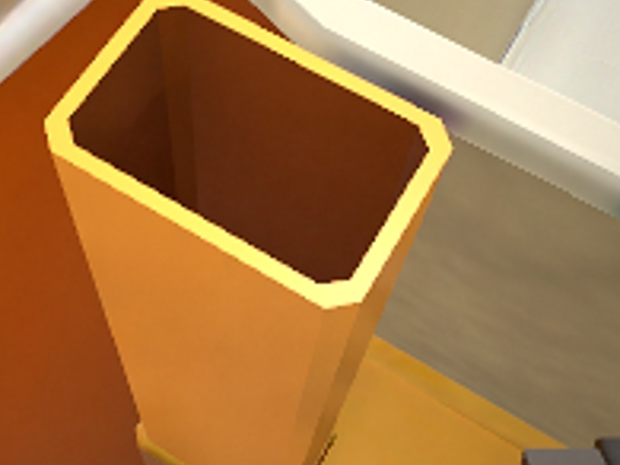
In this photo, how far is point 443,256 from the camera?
5.99 inches

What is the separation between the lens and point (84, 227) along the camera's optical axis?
10.1 cm

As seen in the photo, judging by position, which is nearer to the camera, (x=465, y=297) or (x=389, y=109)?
(x=389, y=109)

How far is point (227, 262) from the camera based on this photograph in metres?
0.086

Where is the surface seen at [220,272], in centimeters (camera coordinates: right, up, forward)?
(-0.8, -0.4, 8.9)

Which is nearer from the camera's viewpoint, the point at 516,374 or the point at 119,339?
the point at 119,339

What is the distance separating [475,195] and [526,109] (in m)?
0.029

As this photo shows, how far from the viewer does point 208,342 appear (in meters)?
0.112

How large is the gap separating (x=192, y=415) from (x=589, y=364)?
0.211 feet

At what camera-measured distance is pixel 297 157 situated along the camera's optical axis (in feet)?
0.357

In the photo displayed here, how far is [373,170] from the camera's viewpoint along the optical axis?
102 millimetres

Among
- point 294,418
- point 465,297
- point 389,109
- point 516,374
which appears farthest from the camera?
point 516,374

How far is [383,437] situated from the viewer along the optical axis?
0.202 metres

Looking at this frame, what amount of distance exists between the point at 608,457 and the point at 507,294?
0.180 feet

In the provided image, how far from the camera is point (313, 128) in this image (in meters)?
0.102

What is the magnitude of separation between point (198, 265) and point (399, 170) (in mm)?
23

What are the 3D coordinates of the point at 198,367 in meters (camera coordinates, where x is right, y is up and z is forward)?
(-0.014, -0.017, 0.124)
